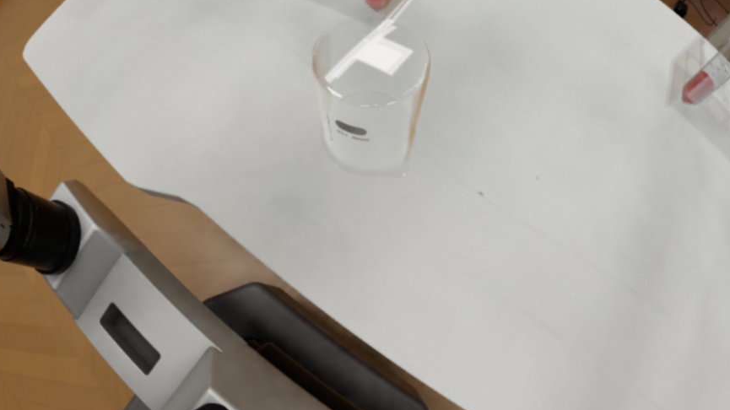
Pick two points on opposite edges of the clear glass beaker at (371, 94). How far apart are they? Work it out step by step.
Real span ≈ 6.2 cm
Edge pixels: (315, 91), (422, 98)
Apparent span = sqrt((422 - 315)^2 + (98 - 91)^2) = 107 px
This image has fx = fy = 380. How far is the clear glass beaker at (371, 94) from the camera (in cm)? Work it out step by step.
Depth = focal length * real span / apparent span = 380 * 6.2 / 107 = 22.0 cm
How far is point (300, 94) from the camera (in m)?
0.32
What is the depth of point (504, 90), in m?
0.31
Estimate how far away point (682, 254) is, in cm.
26.5
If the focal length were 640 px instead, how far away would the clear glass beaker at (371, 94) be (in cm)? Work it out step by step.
Depth = focal length * real span / apparent span = 640 * 6.2 / 107 = 37.1 cm
